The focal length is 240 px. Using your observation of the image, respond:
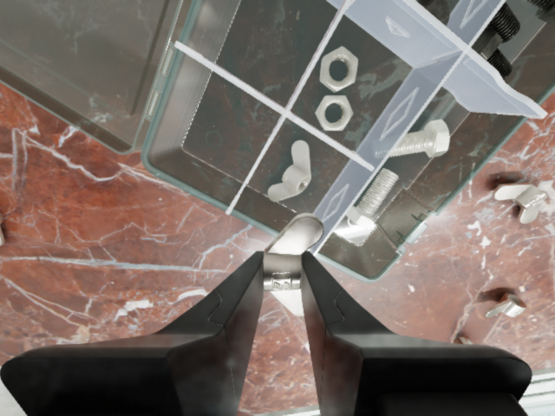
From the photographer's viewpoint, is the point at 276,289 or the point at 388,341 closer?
the point at 388,341

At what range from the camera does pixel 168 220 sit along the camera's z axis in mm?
227

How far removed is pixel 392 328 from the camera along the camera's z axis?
0.267 metres

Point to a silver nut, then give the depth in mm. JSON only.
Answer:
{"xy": [319, 113], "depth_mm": 167}

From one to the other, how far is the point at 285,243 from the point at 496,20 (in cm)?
18.9

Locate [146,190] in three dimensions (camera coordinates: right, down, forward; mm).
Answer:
(-114, -16, 216)

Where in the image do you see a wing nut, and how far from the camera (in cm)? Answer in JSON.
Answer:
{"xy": [280, 282], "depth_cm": 9.8}

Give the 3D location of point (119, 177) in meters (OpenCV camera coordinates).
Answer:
(-0.135, -0.027, 0.213)

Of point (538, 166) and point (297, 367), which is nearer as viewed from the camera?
point (538, 166)

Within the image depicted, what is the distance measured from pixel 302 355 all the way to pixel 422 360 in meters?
0.302

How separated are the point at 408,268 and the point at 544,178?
13.6 cm

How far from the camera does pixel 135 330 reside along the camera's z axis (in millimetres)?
288

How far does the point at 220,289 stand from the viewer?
3.10 inches

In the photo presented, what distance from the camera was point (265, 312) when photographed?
267mm

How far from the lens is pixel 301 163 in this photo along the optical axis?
0.183 m

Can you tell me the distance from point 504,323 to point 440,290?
0.098 meters

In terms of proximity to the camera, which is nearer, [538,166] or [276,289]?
[276,289]

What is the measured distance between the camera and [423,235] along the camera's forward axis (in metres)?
0.217

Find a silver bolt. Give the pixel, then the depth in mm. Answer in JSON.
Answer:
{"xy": [427, 139], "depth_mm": 163}

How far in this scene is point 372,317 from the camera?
6.2cm
